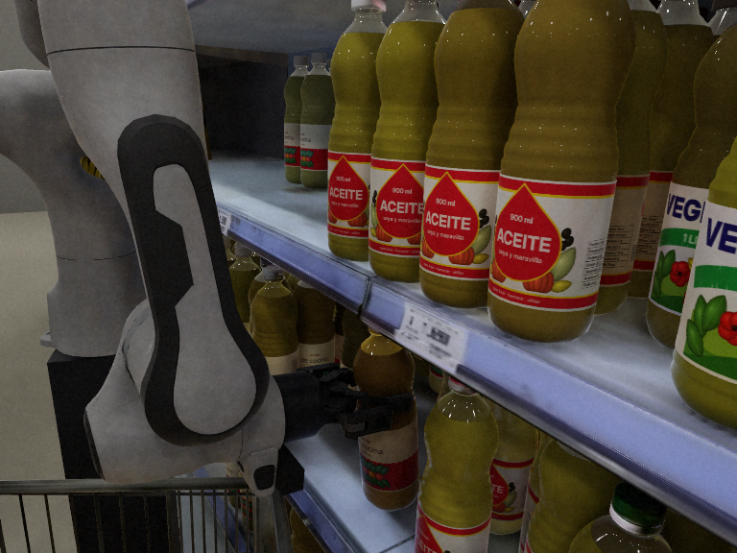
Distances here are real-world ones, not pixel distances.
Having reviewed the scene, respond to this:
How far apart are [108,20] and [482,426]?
45.7 cm

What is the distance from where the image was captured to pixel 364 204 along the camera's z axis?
1.793 feet

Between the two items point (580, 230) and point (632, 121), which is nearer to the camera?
point (580, 230)

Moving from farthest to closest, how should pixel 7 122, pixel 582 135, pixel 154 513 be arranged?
1. pixel 154 513
2. pixel 7 122
3. pixel 582 135

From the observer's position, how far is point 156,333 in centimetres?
39.4

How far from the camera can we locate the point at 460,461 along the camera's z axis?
1.668ft

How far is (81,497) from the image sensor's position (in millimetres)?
819

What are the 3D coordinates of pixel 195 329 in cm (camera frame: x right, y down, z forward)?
(-13.0, 4.0, 39.7)

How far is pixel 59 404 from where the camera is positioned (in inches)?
30.27

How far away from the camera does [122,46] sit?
0.381 metres

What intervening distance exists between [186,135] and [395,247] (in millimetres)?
202

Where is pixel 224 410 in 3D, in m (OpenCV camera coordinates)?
(-0.111, 0.103, 0.408)

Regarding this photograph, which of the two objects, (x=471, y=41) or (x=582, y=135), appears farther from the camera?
(x=471, y=41)

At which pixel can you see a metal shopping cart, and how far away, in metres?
(275, 523), 0.603 metres

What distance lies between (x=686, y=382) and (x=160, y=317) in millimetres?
341

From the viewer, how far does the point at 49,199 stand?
71.5cm

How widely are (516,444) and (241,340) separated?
0.378 meters

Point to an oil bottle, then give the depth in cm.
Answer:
(565, 141), 33.5 cm

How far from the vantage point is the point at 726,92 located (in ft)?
1.048
